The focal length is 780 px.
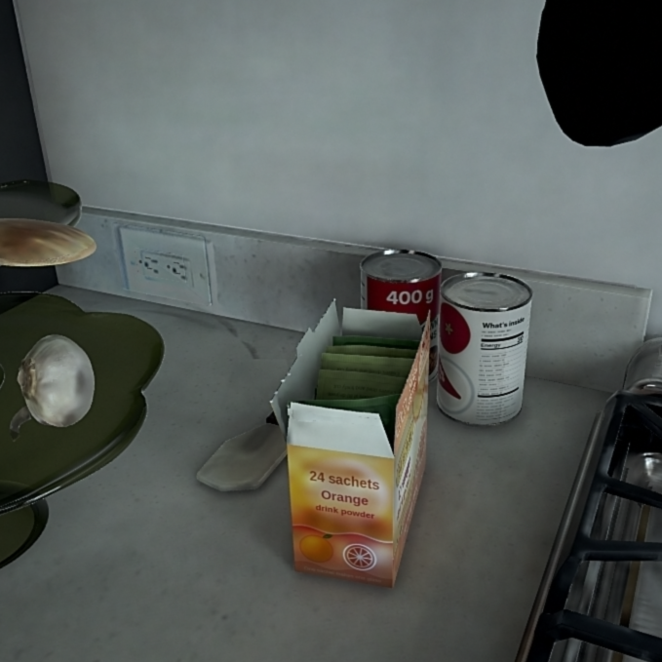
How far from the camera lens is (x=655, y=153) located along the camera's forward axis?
2.068 ft

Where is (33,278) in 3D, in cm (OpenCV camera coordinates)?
(-35.6, -6.3, 94.1)

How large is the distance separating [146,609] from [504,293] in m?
0.37

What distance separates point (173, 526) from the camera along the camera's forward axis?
1.865 ft

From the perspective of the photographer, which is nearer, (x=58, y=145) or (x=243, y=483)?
(x=243, y=483)

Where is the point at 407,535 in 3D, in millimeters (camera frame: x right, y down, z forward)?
(54, 144, 551)

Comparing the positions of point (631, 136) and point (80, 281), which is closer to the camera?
point (631, 136)

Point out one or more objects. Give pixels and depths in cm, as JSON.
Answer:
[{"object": "kitchen utensil", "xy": [241, 472], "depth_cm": 61.3}, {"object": "garlic bulb", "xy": [60, 369], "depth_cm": 46.9}, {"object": "wooden spoon", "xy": [33, 250], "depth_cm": 39.1}, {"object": "stove grate", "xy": [640, 425], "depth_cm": 62.0}, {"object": "tin can", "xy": [480, 338], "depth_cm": 63.2}]

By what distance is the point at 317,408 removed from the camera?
1.505 feet

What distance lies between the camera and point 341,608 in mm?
495

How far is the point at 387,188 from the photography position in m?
0.75

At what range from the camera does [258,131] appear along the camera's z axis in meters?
0.79

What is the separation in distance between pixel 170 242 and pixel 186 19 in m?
0.23

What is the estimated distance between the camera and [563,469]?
61.4cm

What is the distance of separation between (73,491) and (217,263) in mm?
323

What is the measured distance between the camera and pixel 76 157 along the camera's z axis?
0.91 metres

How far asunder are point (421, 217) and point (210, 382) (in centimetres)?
25.7

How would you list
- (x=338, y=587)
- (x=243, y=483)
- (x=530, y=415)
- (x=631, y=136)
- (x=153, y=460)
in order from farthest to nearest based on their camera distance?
(x=530, y=415) > (x=153, y=460) > (x=243, y=483) > (x=338, y=587) > (x=631, y=136)
